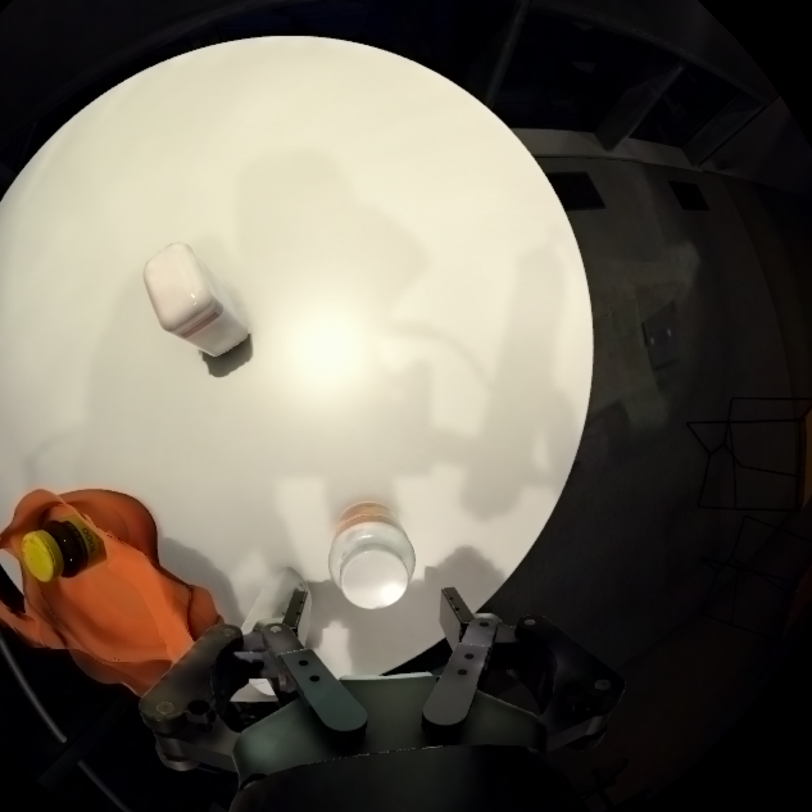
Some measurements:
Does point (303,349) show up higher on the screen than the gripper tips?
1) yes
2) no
1
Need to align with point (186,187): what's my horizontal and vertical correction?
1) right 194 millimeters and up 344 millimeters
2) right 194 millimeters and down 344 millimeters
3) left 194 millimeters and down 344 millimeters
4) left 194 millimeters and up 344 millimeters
4
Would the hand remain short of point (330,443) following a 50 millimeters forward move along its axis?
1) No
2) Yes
2
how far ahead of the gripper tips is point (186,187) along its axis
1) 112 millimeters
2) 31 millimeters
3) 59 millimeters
1
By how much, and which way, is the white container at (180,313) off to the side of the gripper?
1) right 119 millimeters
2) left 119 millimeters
2
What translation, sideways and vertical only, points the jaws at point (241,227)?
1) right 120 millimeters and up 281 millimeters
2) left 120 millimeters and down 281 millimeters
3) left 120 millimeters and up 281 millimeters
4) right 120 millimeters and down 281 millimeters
3
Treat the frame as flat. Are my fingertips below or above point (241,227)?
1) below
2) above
1
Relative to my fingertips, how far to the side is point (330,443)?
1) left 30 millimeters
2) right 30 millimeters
1
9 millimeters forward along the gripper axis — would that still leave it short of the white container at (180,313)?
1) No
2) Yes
2
